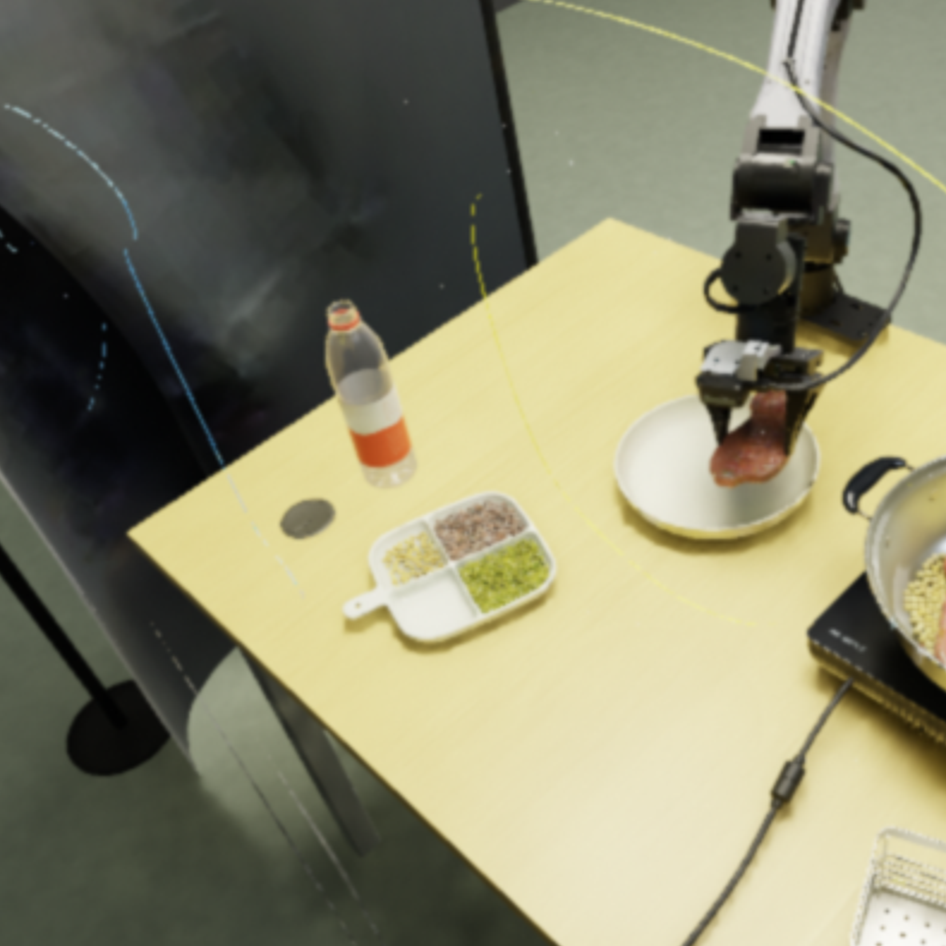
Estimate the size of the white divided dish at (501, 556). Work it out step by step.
Physical size ≈ 20.6 cm
Edges: (347, 617), (536, 531)
Size in the image = √((536 - 347)² + (617 - 531)²) = 208 px
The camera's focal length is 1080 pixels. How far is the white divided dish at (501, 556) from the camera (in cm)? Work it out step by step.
Distance from the camera = focal length · physical size / size in the image = 1080 · 20.6 / 208 = 107.0 cm
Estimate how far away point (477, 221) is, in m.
1.788
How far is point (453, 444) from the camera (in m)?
1.239
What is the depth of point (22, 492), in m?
1.477
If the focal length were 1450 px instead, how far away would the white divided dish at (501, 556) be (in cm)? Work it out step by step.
Distance from the camera = focal length · physical size / size in the image = 1450 · 20.6 / 208 = 143.6 cm
